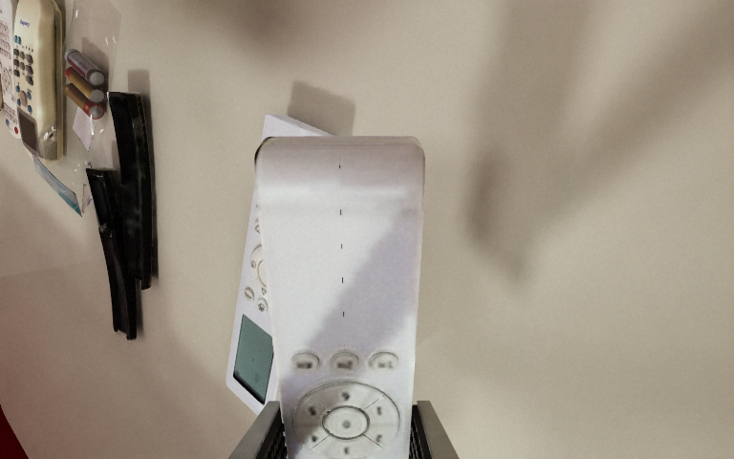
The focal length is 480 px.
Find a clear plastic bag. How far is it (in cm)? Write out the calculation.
Position in the image: (61, 160)
Endpoints: (59, 195), (112, 4)
Apparent size = √((112 - 59)² + (195 - 4)²) = 198 px
Actual size ≈ 18.1 cm
Distance from the camera = focal length × actual size / apparent size = 480 × 18.1 / 198 = 43.9 cm
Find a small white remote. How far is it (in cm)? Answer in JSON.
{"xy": [333, 195], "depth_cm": 11.5}
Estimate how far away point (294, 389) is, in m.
0.143
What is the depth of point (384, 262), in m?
0.123
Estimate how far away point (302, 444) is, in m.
0.154
